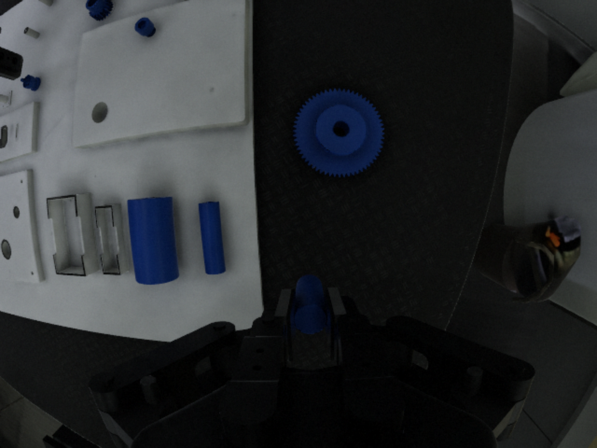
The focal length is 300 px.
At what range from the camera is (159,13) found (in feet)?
0.577

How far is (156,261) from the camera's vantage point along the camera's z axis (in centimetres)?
18.3

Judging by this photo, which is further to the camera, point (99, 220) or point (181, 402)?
point (99, 220)

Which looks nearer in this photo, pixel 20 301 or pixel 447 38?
pixel 447 38

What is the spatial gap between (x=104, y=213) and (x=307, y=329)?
7.30 inches

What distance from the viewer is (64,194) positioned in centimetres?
21.0

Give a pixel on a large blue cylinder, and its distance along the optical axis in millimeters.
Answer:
(155,259), 183 millimeters

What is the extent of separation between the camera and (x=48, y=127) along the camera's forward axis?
202 mm

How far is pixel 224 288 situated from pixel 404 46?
0.231 metres

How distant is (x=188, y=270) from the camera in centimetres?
21.5

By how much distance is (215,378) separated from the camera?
102mm

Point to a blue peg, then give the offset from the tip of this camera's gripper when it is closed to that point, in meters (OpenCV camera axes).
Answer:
(310, 292), offset (0.000, -0.009, 0.002)

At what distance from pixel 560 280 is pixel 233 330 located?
0.893 m

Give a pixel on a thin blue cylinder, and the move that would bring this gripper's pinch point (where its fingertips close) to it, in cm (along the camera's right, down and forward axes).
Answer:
(212, 254), offset (-6.4, -2.4, 4.9)

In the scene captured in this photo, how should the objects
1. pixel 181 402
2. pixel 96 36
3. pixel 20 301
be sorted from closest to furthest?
pixel 181 402 < pixel 96 36 < pixel 20 301

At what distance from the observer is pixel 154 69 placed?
18.2 cm

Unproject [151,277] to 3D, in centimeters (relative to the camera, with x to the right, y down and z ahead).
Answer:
(-9.8, 3.6, 18.3)

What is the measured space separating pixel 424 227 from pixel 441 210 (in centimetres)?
1.9

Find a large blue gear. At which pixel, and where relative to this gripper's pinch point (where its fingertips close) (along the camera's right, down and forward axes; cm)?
(331, 156), offset (1.6, -9.0, 4.9)

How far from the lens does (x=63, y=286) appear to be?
22.2 centimetres

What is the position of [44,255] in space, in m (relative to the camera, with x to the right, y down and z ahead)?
(-0.247, 0.030, 0.218)

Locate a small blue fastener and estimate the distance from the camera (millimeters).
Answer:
(148, 29), 167 millimeters
